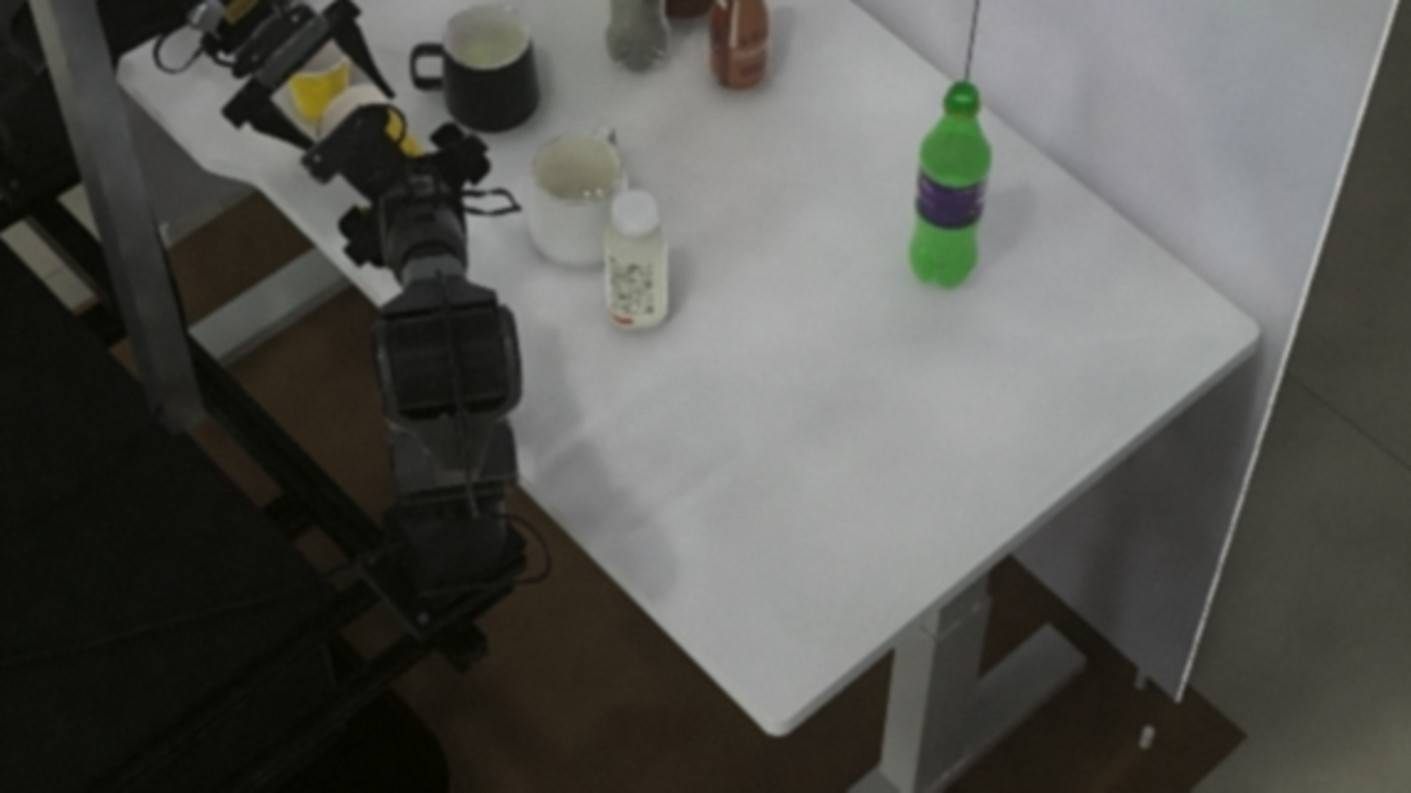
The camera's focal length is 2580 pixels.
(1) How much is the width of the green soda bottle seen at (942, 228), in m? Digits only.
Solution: 0.06
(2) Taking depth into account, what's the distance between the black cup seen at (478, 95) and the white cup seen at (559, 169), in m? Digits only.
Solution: 0.11
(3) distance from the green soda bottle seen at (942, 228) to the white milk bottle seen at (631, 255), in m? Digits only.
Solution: 0.27
